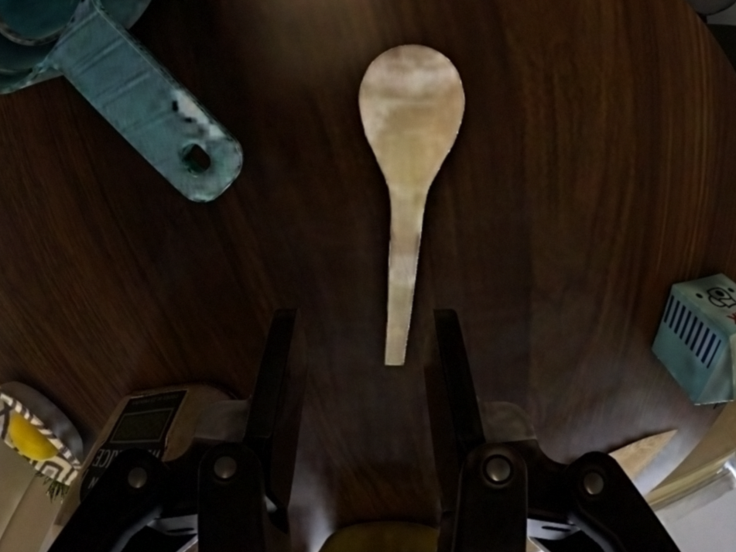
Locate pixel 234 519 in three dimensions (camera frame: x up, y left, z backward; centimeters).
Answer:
(-3.9, 2.2, -4.8)

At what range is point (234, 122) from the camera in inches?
5.15

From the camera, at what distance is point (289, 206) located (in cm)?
14.8

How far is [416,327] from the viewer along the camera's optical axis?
17.7cm

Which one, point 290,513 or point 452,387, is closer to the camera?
point 452,387

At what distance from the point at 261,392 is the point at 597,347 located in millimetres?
195

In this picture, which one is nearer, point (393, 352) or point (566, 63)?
point (566, 63)

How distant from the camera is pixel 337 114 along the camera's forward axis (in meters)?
0.130

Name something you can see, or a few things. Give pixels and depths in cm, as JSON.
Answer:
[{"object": "large teal measuring cup", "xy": [83, 57], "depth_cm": 6.6}, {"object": "cream spoon", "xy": [421, 104], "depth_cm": 12.5}, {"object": "light blue milk carton", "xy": [720, 348], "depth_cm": 12.0}]

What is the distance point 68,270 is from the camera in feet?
0.539

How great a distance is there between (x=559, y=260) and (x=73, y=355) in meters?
0.309

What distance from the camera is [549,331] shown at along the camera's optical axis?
17.8cm

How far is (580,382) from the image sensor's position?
19.9cm

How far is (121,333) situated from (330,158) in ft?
0.535

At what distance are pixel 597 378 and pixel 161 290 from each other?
0.263 m

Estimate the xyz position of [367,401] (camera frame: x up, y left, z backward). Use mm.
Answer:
(-72, 1, -204)

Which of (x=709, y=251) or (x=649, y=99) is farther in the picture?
(x=709, y=251)

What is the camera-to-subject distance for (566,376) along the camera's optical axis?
0.641 ft
